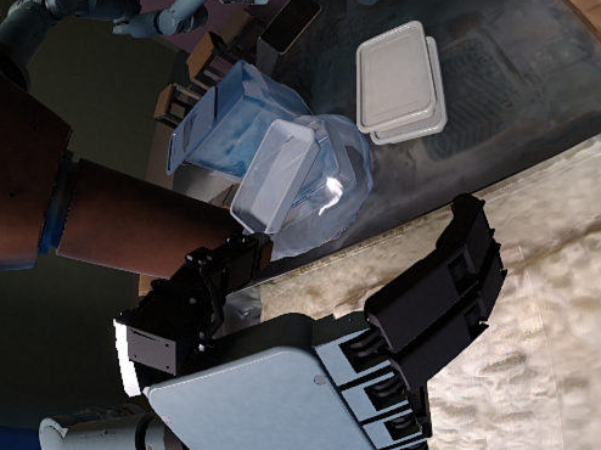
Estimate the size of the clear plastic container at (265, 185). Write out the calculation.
True size ≈ 15.2 cm
Opposite edges: (248, 230), (301, 125)
Apparent size = √((301 − 248)² + (230 − 125)²) = 118 px
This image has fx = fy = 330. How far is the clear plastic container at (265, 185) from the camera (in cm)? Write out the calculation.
Distance = focal length × true size ÷ apparent size = 330 × 15.2 ÷ 118 = 42.5 cm
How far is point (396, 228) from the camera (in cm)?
32.6
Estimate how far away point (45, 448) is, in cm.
14.7
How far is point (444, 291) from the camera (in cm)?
13.1
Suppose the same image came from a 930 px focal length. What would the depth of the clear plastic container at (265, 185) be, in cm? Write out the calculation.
Distance = focal length × true size ÷ apparent size = 930 × 15.2 ÷ 118 = 119.8 cm
